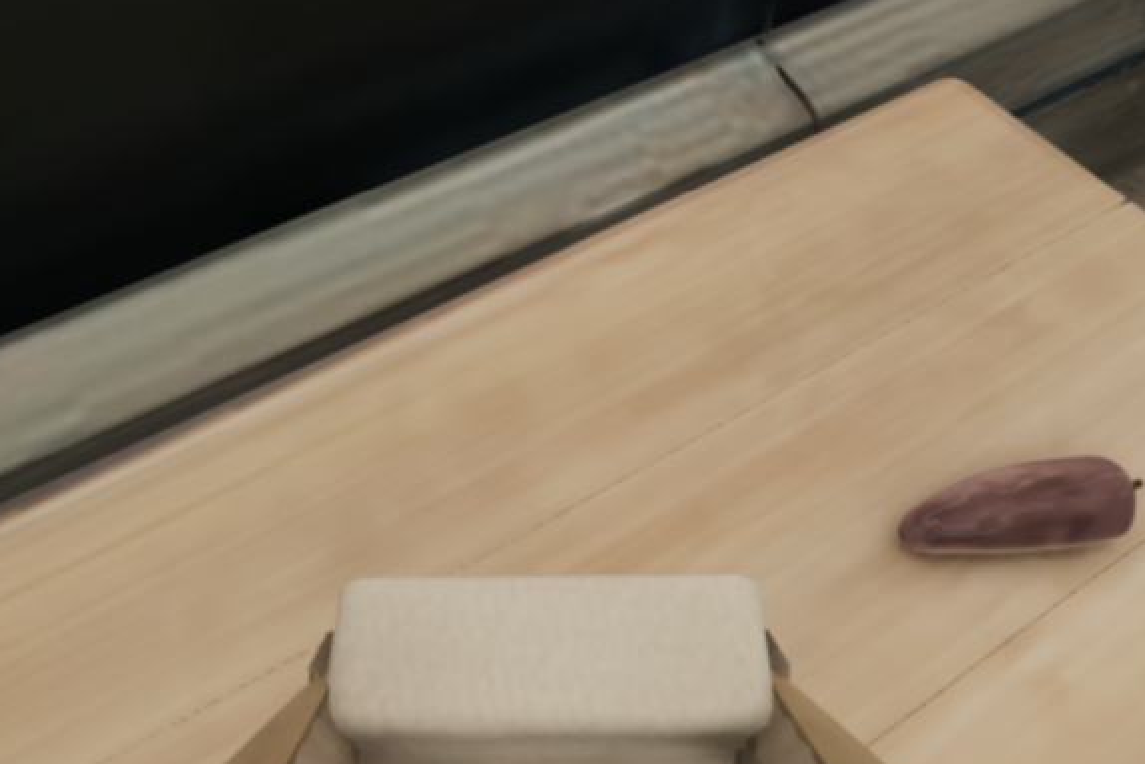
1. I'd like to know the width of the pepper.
about 0.038 m
